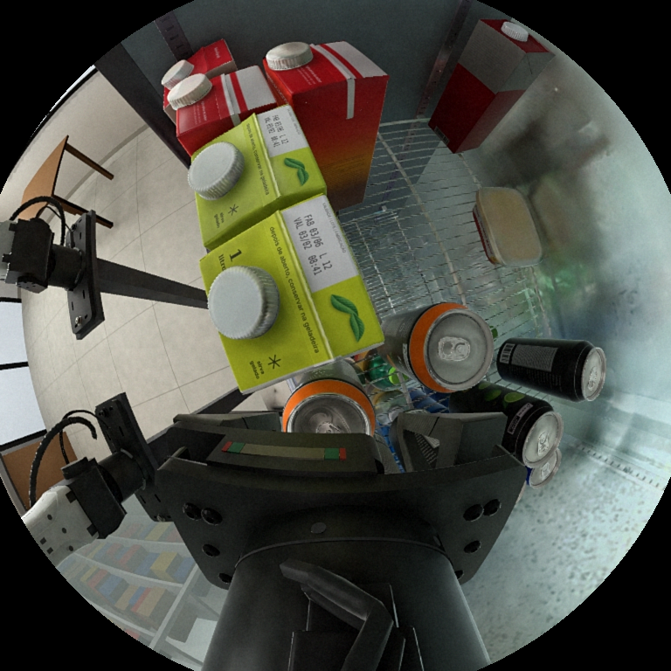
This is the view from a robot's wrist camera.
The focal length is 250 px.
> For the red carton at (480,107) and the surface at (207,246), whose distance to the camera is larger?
The red carton at (480,107).
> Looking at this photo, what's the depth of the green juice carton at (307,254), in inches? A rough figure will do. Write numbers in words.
Four inches.
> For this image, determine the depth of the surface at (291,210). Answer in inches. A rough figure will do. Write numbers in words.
Four inches.
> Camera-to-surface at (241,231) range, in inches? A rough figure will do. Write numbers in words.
Five inches.
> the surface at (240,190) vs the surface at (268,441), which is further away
The surface at (240,190).
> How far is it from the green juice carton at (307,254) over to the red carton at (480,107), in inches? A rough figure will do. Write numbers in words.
Thirteen inches.
